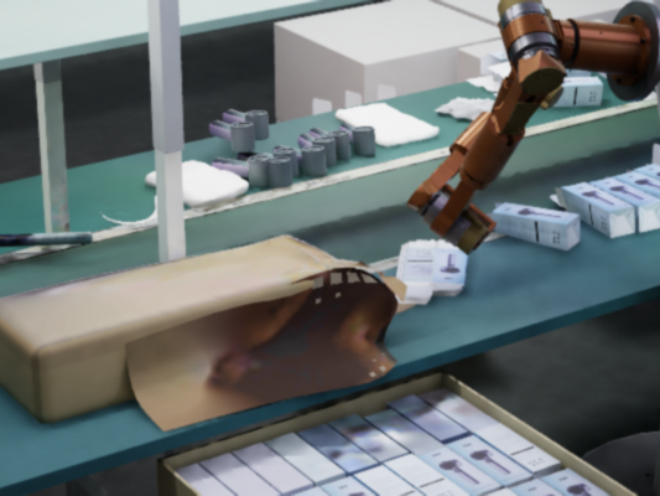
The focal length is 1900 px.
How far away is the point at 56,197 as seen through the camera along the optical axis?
3660 millimetres

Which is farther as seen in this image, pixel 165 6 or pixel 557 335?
pixel 557 335

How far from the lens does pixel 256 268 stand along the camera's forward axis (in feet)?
10.655

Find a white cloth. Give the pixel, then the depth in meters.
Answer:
[202,182], 3.943 meters

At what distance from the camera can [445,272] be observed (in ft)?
11.586

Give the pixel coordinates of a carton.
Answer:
(586,205)

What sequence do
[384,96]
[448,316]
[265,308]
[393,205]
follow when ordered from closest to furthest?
[265,308]
[448,316]
[393,205]
[384,96]

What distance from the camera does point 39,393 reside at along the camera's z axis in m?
3.002

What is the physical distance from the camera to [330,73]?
538.6 centimetres

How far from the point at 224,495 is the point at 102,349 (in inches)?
11.99

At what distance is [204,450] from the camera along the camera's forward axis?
3091mm

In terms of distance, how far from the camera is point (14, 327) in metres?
3.040

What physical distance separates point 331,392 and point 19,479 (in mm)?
559

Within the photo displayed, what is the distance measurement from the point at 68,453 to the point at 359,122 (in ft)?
5.111

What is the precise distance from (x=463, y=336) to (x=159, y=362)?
0.560 m

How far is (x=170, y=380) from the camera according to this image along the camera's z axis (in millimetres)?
3099

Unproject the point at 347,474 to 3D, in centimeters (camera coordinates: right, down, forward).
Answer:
(2.8, 36.4, 306.0)

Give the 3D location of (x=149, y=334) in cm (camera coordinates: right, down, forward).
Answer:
(-29.2, 13.9, 307.3)

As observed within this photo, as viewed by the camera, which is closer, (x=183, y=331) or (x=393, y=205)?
(x=183, y=331)
